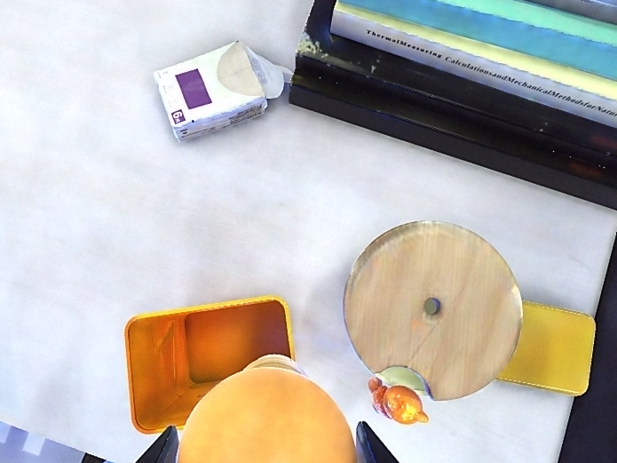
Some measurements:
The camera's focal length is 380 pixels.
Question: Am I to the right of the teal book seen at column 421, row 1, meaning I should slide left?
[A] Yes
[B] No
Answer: B

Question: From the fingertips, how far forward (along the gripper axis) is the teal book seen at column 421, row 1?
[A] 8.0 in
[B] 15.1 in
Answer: A

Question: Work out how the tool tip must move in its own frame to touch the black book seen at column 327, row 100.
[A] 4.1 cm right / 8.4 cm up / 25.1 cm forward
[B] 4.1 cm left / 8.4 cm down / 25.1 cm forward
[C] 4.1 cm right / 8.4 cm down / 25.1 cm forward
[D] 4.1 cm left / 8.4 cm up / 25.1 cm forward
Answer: A

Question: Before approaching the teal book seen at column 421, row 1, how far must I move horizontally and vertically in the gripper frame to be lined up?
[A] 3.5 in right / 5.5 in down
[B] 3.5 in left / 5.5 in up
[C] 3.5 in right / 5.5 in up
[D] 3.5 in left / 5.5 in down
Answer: C

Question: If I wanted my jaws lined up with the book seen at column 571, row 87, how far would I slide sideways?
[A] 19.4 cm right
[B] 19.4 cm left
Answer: A

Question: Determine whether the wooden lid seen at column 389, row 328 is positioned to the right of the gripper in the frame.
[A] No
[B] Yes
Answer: B

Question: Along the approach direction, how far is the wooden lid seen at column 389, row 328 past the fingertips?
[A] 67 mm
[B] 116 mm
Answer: B

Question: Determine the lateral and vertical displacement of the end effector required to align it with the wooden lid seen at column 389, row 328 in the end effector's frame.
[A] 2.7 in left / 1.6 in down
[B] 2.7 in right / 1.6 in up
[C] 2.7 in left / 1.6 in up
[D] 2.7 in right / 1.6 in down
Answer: D

